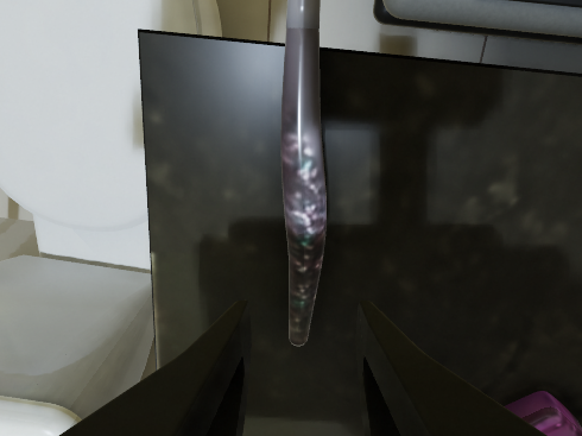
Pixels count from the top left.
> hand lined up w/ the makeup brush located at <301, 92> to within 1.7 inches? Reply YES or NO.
NO.
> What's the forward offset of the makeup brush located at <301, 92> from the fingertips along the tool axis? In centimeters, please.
1.9 centimeters.
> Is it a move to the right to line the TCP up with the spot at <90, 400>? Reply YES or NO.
NO.
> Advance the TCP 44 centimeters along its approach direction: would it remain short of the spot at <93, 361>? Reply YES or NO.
NO.
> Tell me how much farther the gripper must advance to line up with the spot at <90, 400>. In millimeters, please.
202 millimeters.
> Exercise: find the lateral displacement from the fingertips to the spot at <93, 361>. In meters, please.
Left 0.222 meters.
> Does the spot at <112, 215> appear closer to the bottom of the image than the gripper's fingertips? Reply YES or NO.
NO.
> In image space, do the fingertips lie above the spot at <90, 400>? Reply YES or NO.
YES.
